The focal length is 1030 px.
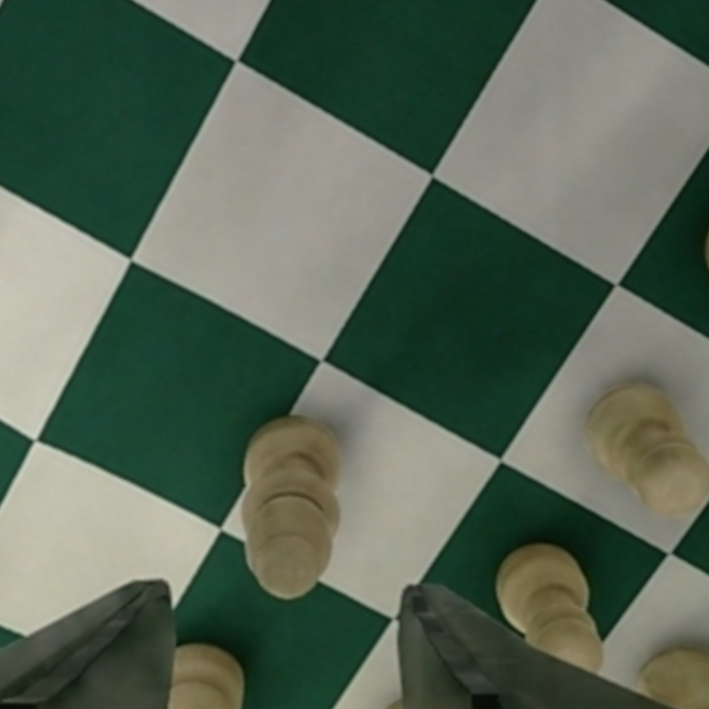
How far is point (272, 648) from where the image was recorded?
197 millimetres

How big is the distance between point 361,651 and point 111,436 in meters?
0.063

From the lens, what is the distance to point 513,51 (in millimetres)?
168

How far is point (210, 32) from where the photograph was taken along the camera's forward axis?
0.163 metres

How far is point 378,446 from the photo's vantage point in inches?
7.31

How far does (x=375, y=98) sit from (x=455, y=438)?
0.061m

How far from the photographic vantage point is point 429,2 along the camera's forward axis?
165 millimetres

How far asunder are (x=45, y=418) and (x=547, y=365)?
0.088 meters

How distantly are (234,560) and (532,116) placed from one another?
9.5cm

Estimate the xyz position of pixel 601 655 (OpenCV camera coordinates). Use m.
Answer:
(0.040, 0.048, 0.168)

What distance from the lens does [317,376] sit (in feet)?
0.597

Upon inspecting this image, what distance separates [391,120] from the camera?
17.0cm

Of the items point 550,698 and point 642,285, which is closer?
point 550,698

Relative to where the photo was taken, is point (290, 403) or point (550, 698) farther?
point (290, 403)

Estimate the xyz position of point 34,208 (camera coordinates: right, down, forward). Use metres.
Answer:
(-0.053, -0.024, 0.169)

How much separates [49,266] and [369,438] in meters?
0.063

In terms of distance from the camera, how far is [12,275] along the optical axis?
173mm

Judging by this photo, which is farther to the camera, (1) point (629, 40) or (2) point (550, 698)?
(1) point (629, 40)

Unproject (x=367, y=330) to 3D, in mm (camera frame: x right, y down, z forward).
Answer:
(2, -4, 180)

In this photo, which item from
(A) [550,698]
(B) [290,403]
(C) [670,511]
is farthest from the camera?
(B) [290,403]

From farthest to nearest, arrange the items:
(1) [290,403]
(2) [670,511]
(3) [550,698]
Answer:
1. (1) [290,403]
2. (2) [670,511]
3. (3) [550,698]

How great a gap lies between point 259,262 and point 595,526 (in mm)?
79

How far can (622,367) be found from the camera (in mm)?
184
